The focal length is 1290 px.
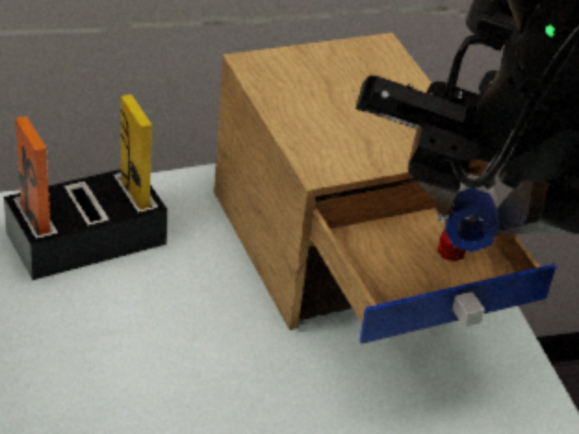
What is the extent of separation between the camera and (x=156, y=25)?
1263 mm

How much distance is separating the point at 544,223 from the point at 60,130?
2.470 feet

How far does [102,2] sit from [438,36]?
1.140ft

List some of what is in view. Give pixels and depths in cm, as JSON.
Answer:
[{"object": "orange rectangular tile", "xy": [34, 212], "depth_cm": 83.4}, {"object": "yellow rectangular tile", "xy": [138, 154], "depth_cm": 84.0}, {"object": "black tile rack", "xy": [77, 242], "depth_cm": 84.4}]

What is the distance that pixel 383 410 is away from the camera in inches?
31.04

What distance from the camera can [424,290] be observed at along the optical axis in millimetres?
754

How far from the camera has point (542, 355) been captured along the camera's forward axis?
0.836 m

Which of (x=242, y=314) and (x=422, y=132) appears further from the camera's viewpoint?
(x=242, y=314)

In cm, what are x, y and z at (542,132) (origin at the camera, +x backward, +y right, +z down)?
(-58.8, 11.7, -3.9)

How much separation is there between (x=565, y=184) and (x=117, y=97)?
73.1 cm

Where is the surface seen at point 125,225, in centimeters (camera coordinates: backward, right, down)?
(-85.5, -10.6, 0.6)

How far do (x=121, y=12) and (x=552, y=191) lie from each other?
673mm

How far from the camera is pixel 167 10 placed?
125.5 cm

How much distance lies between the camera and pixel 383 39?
88.8cm

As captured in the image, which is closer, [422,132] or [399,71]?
[422,132]

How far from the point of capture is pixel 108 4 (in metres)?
1.237

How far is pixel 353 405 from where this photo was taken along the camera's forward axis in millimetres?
790
